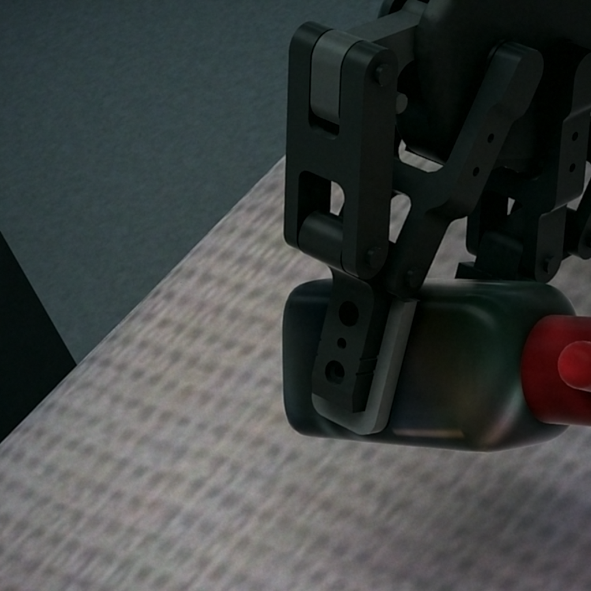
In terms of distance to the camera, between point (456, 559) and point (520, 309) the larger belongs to point (456, 559).
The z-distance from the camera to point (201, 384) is 756 millimeters.
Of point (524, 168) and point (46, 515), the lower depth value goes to point (524, 168).
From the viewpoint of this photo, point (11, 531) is 736 millimeters away.
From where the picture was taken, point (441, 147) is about 567 millimeters away.
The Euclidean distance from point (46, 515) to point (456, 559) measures 147 millimeters.
